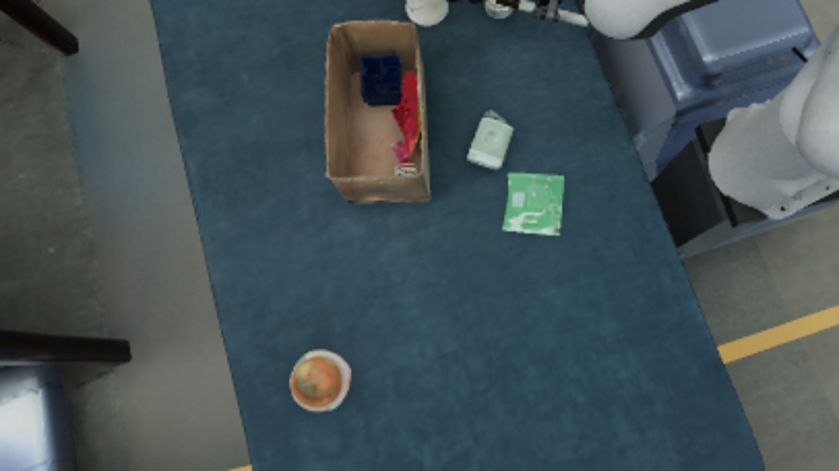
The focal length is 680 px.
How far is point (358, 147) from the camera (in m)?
1.107
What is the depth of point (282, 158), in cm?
111.3
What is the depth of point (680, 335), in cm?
101.6
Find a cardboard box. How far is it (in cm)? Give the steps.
Location: (364, 149)
Opposite edges: (372, 20), (379, 201)
Size in the image = √((379 - 372)² + (201 - 20)²) = 181 px
Physical size ≈ 27.6 cm
Depth = focal length · physical size / size in the image = 680 · 27.6 / 181 = 103.7 cm
